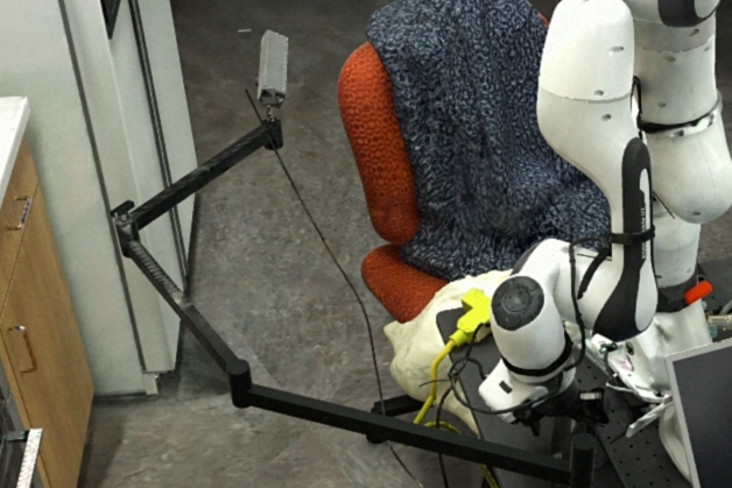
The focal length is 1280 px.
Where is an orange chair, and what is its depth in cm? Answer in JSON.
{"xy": [396, 181], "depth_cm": 249.4}
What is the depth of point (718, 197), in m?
1.69
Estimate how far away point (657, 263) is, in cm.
184.2
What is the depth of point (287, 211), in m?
3.65
